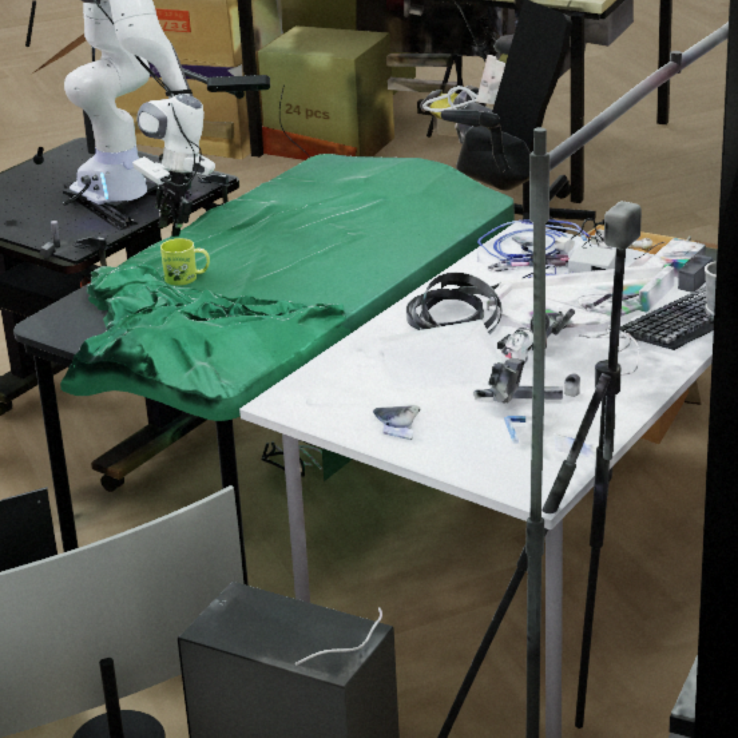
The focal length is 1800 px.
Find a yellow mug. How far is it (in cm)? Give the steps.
Location: (183, 249)
Opposite edges: (183, 238), (188, 283)
Size in pixels = √((188 - 183)² + (283 - 238)²) = 45 px
True size ≈ 12.2 cm
Distance = focal length × true size / size in pixels = 1800 × 12.2 / 45 = 488.0 cm
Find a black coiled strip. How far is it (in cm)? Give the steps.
Location: (467, 288)
Opposite edges: (411, 299), (501, 304)
Size in pixels = √((501 - 411)² + (304 - 299)²) = 90 px
True size ≈ 22.8 cm
Distance = focal length × true size / size in pixels = 1800 × 22.8 / 90 = 456.0 cm
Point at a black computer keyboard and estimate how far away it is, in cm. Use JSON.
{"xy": [654, 332], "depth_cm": 432.9}
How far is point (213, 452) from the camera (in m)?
5.31
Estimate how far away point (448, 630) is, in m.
4.52
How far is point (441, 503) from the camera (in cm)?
503.2
